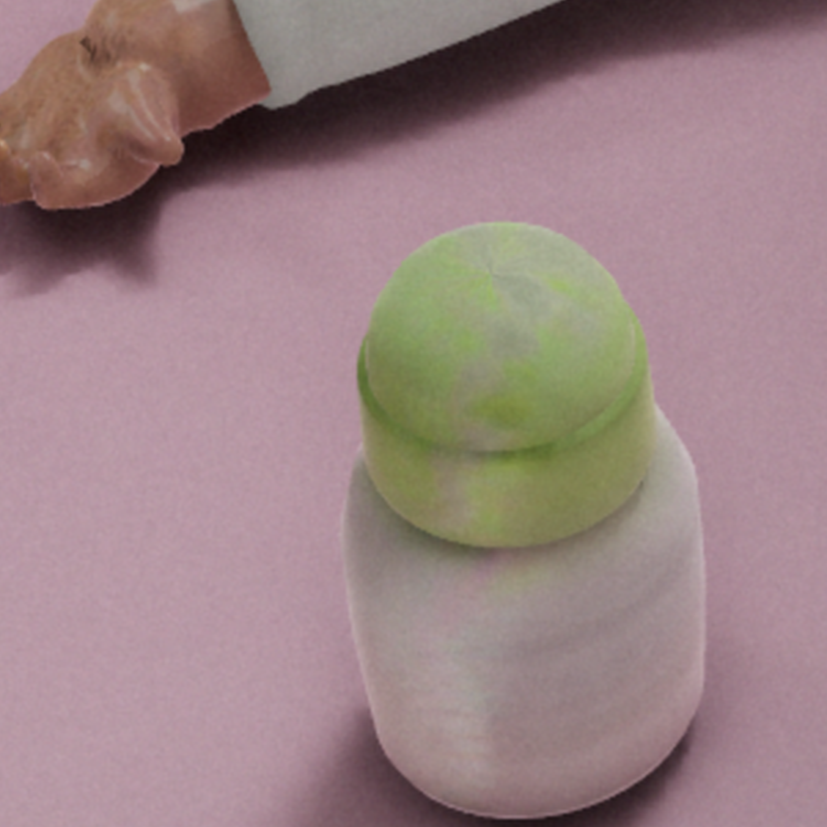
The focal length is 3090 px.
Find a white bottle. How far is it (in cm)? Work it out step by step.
Location: (559, 688)
Edge pixels: (355, 641), (705, 599)
Span in pixels = sqrt((705 - 355)^2 + (641 - 599)^2) = 353 px
Real span: about 5.3 cm
Distance from the camera = focal length * real span / span in pixels = 3090 * 5.3 / 353 = 46.4 cm
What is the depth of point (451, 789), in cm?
48.1
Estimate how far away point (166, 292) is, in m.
0.584
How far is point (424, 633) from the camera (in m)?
0.454
